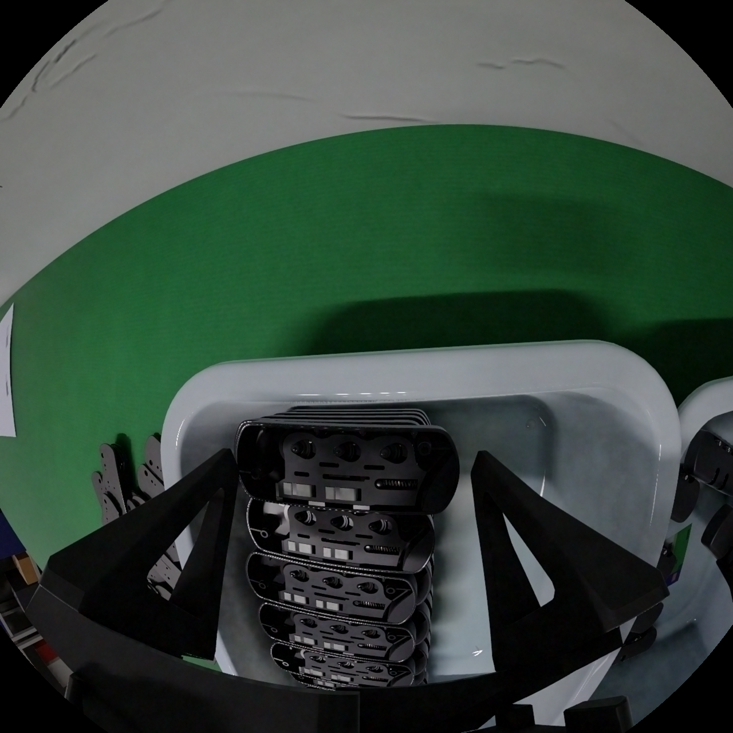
sensor-to-black housing located at (x=350, y=453) distance (mm) = 108
the point at (x=193, y=442) depth (from camera) (mm) = 118
deeper of the point at (x=612, y=156) and the point at (x=368, y=492) = point at (x=612, y=156)
3D distance between the black housing located at (x=350, y=453) and the point at (x=610, y=382) (mm) = 92
dist the point at (x=368, y=492) to the point at (x=193, y=442) (mm) = 78
camera range to the point at (x=610, y=382) (mm) = 74
the point at (x=404, y=567) or the point at (x=141, y=548) in front = point at (x=141, y=548)
depth of the point at (x=534, y=597) (mm) = 71
